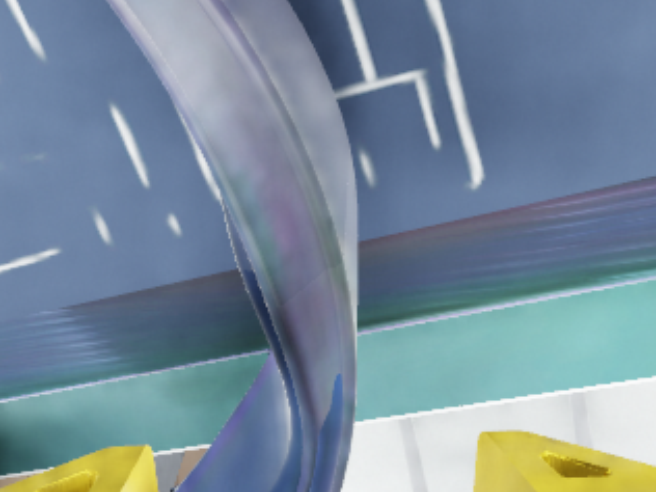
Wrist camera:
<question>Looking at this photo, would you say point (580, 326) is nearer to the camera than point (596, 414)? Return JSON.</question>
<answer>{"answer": true}</answer>
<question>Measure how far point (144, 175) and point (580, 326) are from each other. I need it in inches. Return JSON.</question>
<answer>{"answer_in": 3.4}</answer>
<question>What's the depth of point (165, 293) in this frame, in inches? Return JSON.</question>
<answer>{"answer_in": 5.8}</answer>
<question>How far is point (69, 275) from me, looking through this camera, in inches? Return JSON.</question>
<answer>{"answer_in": 5.8}</answer>
